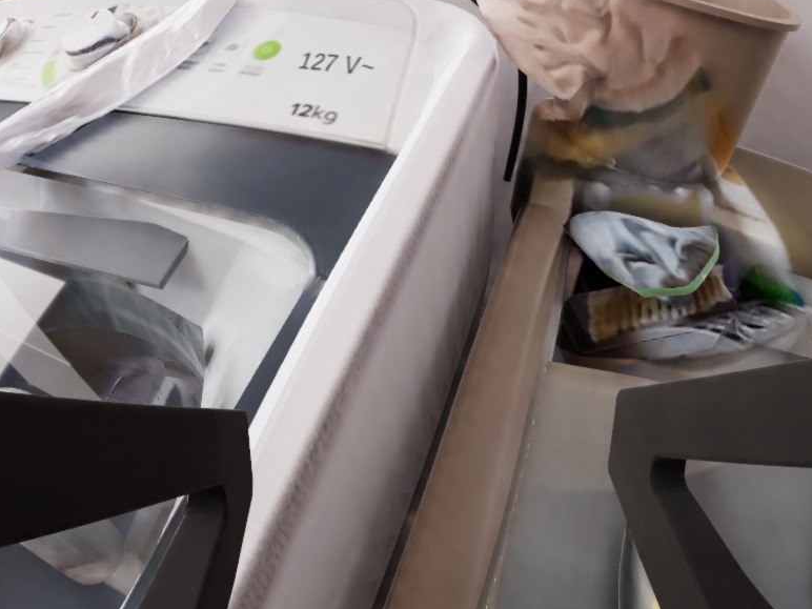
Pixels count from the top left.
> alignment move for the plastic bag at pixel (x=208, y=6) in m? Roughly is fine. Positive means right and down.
[-0.13, -0.18]
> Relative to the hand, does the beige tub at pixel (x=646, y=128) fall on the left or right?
right
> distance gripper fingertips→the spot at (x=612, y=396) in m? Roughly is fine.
0.16
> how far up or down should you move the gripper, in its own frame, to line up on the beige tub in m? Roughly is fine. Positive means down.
-0.08
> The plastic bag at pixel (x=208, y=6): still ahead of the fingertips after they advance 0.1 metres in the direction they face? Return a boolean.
True
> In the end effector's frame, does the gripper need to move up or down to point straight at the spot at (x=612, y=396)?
down
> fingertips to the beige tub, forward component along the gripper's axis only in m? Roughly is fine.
0.20
